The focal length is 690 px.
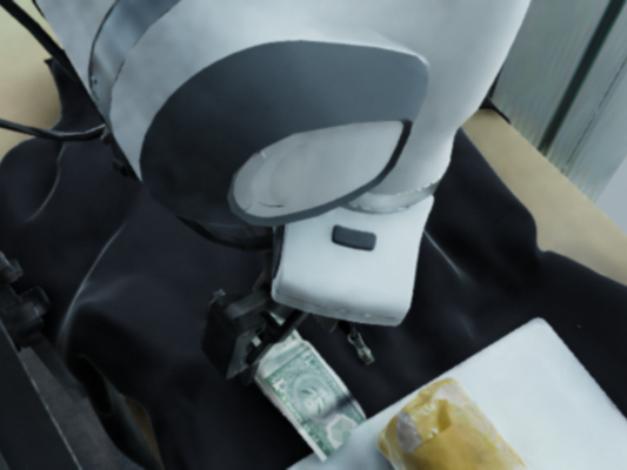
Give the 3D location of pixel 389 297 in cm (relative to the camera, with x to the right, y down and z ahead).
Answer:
(3.5, 2.9, 31.7)

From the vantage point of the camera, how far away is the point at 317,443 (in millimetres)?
491

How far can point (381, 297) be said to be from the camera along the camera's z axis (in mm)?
316

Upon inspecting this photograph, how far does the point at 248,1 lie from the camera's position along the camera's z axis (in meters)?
0.22

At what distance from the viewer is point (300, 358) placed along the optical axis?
54.6 cm

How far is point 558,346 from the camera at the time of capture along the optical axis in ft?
1.83

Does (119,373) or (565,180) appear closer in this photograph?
(119,373)

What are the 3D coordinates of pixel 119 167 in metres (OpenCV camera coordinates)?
(-0.103, -0.036, 0.370)

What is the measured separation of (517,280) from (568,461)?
151mm

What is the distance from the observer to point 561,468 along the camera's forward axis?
50.8cm

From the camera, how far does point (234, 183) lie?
235 mm

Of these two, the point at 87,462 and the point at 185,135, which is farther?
the point at 87,462

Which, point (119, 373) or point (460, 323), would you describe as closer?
point (119, 373)

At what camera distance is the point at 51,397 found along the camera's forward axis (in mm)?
1253

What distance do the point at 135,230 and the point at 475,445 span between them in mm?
328

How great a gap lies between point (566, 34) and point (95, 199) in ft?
1.82

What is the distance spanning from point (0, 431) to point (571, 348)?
44.1 centimetres
